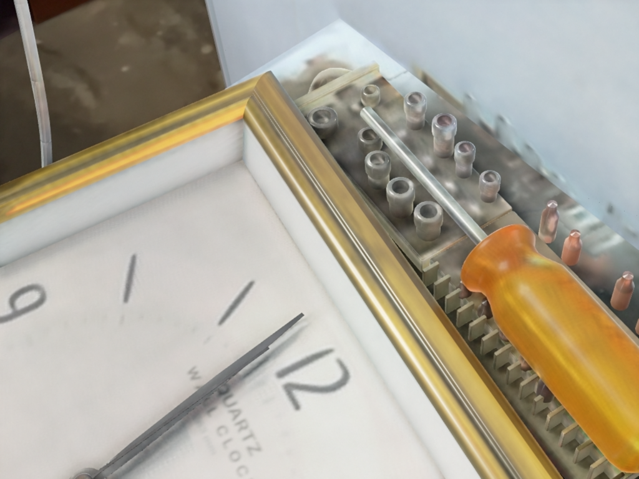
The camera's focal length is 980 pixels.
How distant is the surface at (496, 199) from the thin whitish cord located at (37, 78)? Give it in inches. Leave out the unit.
7.3
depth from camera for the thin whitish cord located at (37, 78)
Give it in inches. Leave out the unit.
15.2
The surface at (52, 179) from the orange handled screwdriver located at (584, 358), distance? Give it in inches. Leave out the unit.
8.2
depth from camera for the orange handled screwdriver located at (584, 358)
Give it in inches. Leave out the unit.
12.0
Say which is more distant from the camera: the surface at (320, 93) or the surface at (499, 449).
surface at (320, 93)
